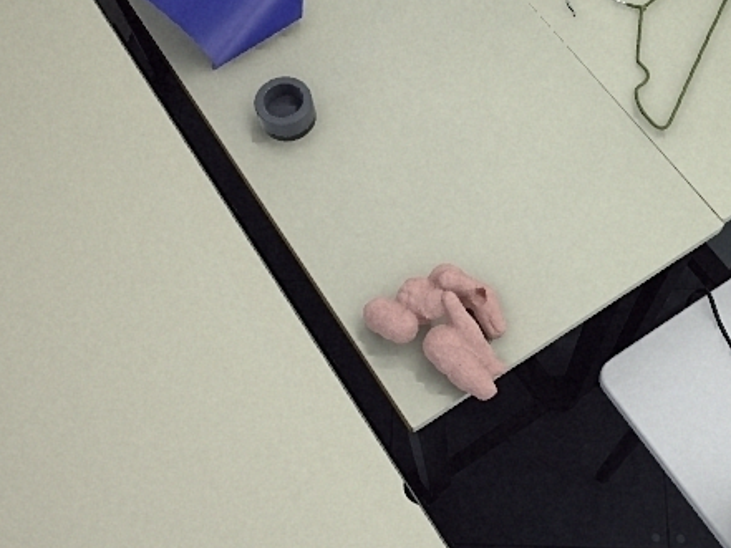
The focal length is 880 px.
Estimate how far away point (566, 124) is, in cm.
98.3
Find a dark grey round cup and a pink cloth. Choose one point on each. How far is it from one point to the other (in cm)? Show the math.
Dark grey round cup: pixel (294, 98), depth: about 99.0 cm
Pink cloth: pixel (441, 346), depth: about 83.8 cm
Gap across the image: about 31.9 cm
Depth gap = 99.0 - 83.8 = 15.2 cm
Straight-line distance = sqrt(gap across the image^2 + depth gap^2) = sqrt(31.9^2 + 15.2^2) = 35.3 cm
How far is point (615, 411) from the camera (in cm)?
165.2
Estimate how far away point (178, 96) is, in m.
1.944
